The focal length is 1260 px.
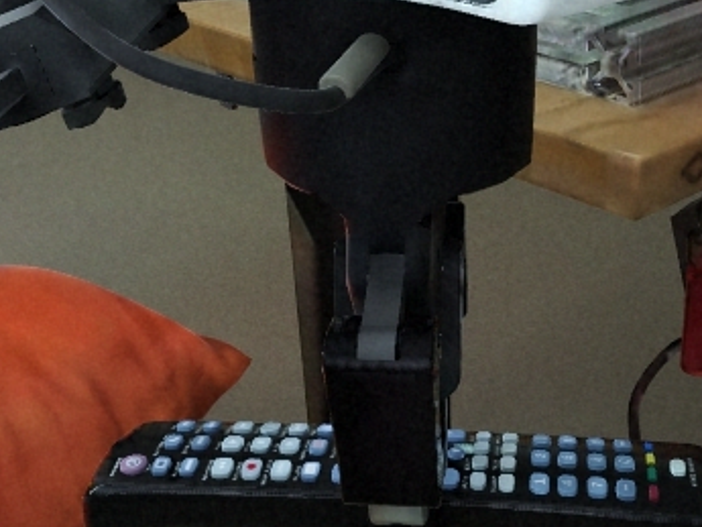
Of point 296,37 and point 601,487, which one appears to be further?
point 601,487

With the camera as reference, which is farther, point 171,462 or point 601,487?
point 171,462

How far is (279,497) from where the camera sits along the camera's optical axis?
38.0 cm

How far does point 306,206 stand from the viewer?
2.789 feet

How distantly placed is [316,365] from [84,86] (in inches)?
25.41

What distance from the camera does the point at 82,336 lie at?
0.640 metres

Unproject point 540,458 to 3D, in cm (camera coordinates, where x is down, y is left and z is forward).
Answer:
(6.0, -5.8, 38.6)

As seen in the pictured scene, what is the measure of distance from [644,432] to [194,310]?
2.597 ft

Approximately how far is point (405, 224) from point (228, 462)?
11.5 cm

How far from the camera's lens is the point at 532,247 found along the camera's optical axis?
7.377 ft

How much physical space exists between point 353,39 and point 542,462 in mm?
153

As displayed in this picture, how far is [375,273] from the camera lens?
1.061ft

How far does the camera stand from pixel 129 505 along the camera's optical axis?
1.278 ft

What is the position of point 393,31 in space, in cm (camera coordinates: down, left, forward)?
(-5.4, -1.0, 29.7)

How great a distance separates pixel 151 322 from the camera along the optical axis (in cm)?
68.2

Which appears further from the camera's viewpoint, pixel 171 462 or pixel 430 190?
pixel 171 462

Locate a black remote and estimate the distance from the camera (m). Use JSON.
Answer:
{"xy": [623, 477], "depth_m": 0.378}

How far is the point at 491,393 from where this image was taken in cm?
182.3
